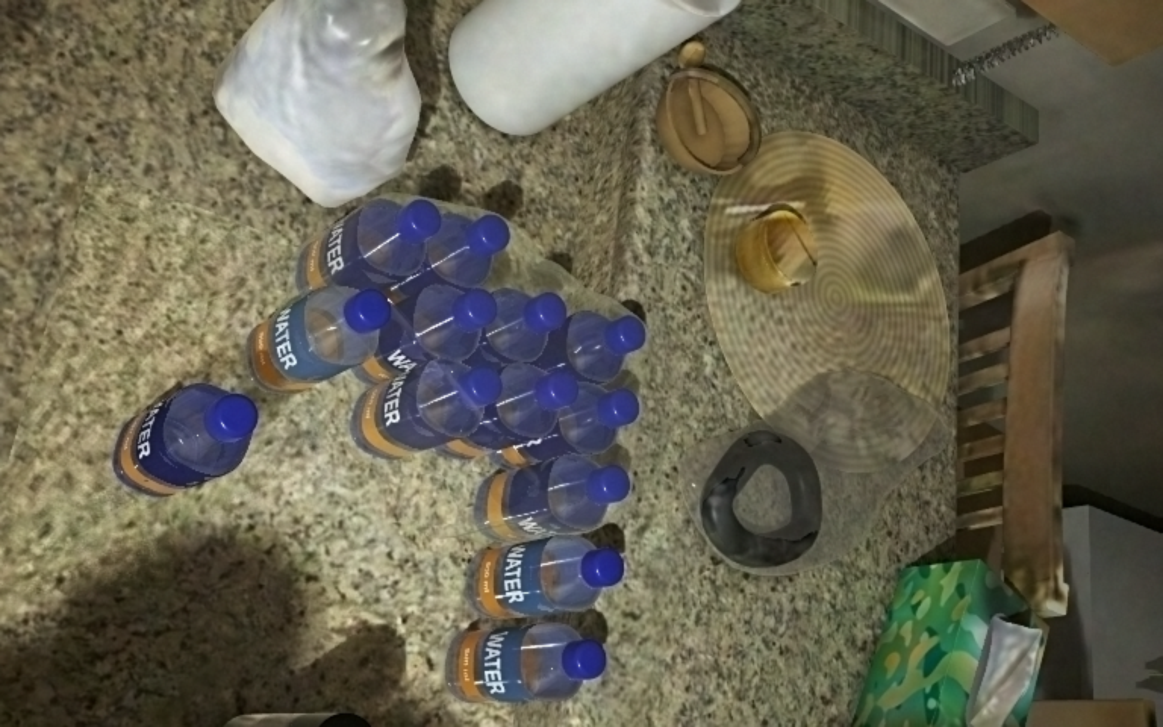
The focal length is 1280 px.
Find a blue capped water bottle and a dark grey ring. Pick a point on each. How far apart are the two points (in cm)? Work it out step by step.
Blue capped water bottle: pixel (473, 679), depth ≈ 106.4 cm
Dark grey ring: pixel (744, 500), depth ≈ 116.2 cm
Gap in the image plane ≈ 27.5 cm
Depth gap = 116.2 − 106.4 = 9.8 cm
Distance = √(gap in the image plane² + depth gap²) = √(27.5² + 9.8²) = 29.2 cm
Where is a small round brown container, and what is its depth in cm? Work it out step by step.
Location: (730, 134)
Edge pixels: (667, 85), (747, 164)
Span in the image = √((747 − 667)² + (164 − 85)²) = 112 px
Physical span ≈ 11.2 cm
Distance = focal length × physical span / span in the image = 1280 × 11.2 / 112 = 128.0 cm
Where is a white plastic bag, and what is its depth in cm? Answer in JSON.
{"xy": [314, 58], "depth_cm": 94.0}
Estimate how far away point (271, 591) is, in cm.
103.3
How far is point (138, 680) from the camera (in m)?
0.957
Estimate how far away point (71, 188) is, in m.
1.009
